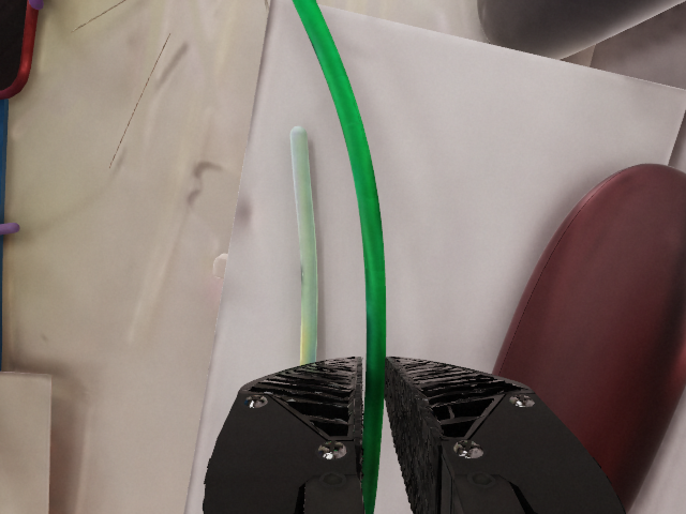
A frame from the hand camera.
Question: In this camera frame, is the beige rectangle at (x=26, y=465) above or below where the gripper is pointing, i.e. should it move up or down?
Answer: In image space, the end effector points at the beige rectangle after moving down.

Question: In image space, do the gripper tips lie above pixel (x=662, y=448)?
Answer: Yes.

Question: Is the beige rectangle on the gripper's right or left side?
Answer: To center on the beige rectangle, the arm must translate left.

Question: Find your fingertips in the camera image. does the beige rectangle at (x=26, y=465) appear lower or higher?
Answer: In the camera image, the beige rectangle at (x=26, y=465) appears lower than the fingertips.

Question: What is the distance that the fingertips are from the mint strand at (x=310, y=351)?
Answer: The mint strand at (x=310, y=351) lies roughly 37 mm from the fingertips.

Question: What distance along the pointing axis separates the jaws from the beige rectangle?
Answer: For the fingertips to be even with the beige rectangle, the arm must advance 111 mm.

